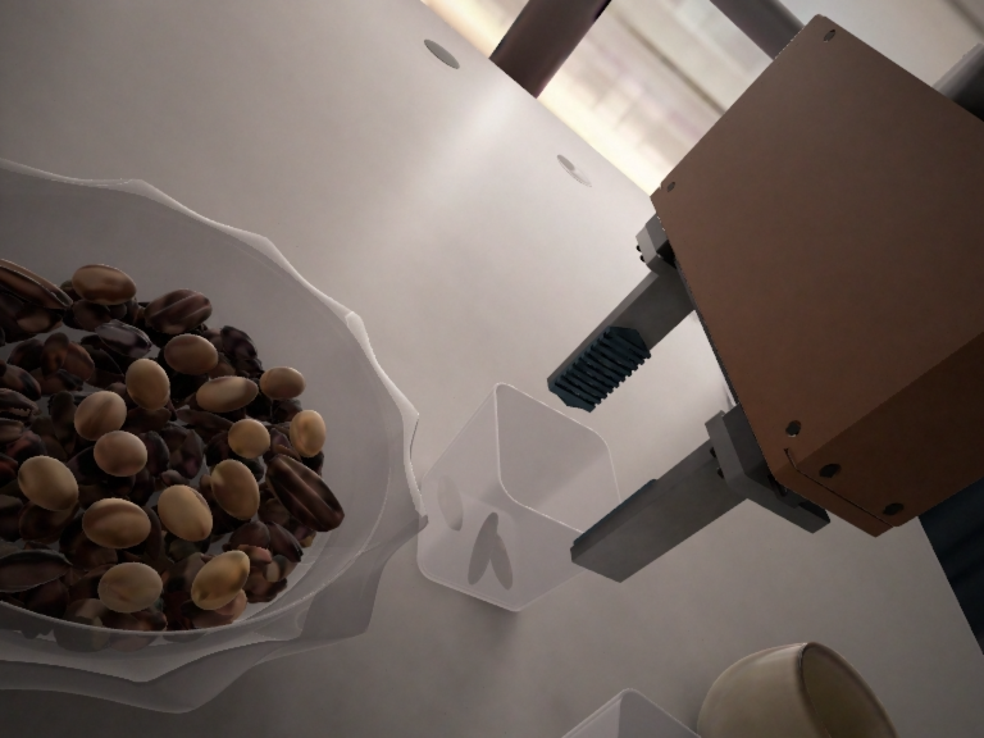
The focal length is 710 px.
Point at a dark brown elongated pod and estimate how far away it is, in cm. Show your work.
Location: (301, 496)
Opposite edges: (270, 460), (337, 527)
Span in the image = sqrt((337 - 270)^2 + (527 - 460)^2) = 95 px
Actual span: about 3.1 cm
Depth = focal length * actual span / span in the image = 710 * 3.1 / 95 = 23.2 cm
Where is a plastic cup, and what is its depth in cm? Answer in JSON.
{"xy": [510, 518], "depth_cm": 25.7}
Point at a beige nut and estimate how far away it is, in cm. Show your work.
Location: (282, 386)
Opposite edges: (260, 383), (306, 383)
Span in the image = 306 - 260 = 46 px
Actual span: about 1.7 cm
Depth = focal length * actual span / span in the image = 710 * 1.7 / 46 = 26.2 cm
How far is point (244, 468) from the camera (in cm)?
22.2
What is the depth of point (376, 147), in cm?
53.1
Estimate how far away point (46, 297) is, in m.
0.220
